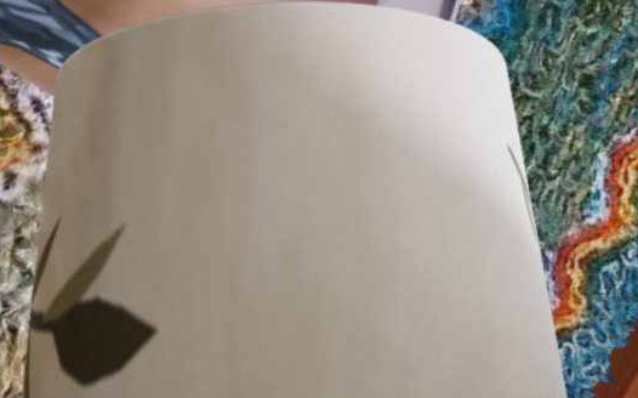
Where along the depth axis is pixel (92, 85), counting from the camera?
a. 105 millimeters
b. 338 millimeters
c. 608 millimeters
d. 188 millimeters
a
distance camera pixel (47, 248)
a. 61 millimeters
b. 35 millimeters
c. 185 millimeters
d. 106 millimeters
d
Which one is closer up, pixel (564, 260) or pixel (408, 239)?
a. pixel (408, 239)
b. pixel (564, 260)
a
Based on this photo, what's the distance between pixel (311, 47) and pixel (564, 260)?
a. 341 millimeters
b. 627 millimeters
a
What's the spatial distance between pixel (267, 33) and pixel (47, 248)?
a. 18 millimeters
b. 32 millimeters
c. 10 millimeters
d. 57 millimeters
b
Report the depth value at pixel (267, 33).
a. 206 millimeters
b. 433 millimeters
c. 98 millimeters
c
